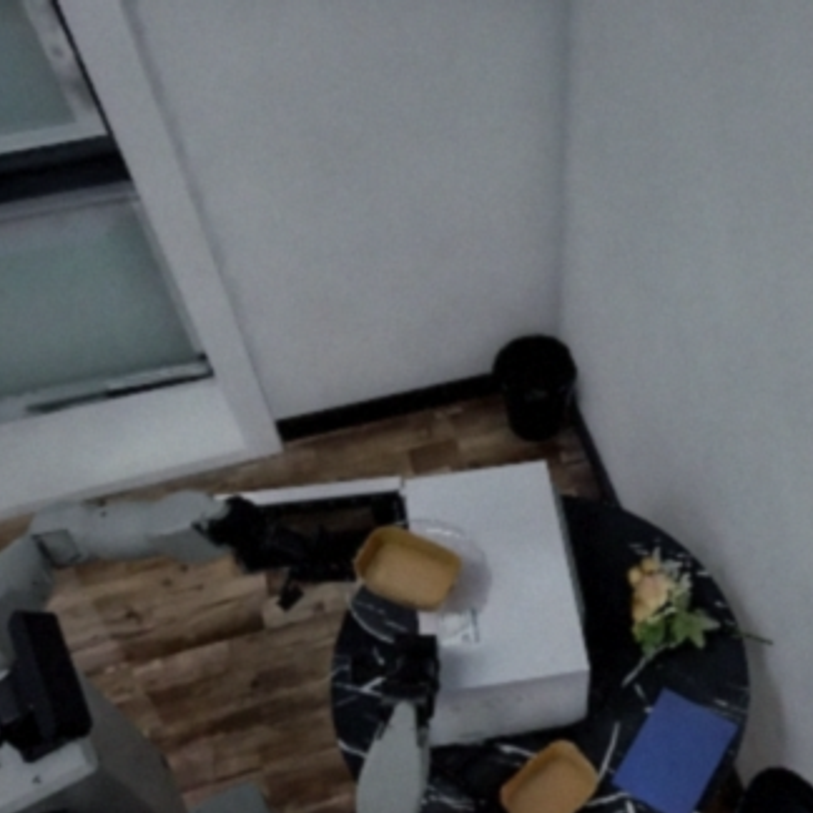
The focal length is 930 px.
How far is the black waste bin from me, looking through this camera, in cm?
305
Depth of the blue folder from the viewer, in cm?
169
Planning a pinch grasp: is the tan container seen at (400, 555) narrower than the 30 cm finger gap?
yes
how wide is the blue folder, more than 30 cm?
no
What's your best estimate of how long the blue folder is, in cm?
21
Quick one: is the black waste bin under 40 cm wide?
yes
